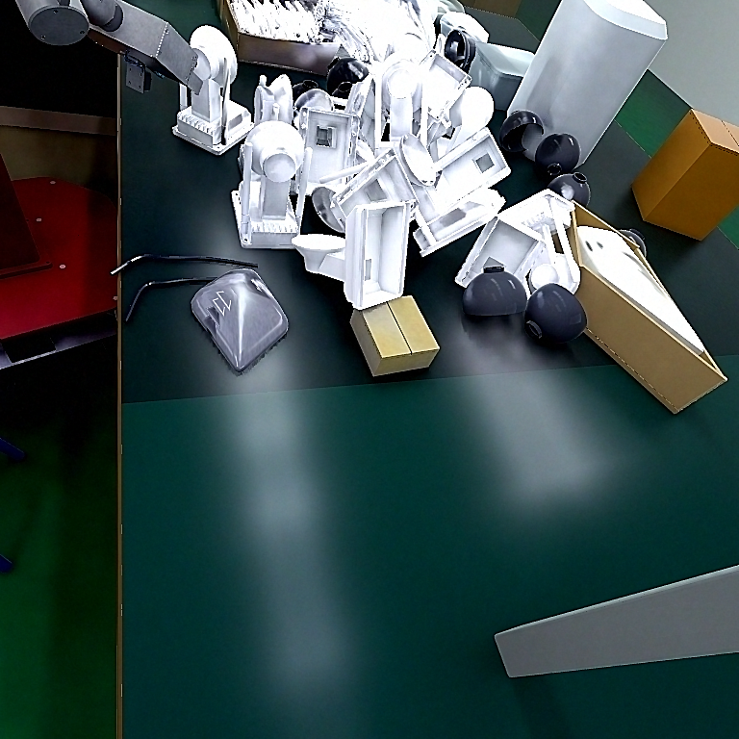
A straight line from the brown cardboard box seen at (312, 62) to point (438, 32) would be 66 centimeters long.
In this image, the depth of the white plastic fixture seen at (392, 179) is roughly 72 centimeters.
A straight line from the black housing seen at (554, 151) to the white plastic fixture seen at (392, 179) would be 55 centimeters long.
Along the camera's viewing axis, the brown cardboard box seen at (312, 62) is 110 centimeters out.
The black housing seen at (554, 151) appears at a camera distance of 106 centimeters.
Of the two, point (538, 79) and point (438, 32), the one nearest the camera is point (538, 79).
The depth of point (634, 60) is 98 centimeters.
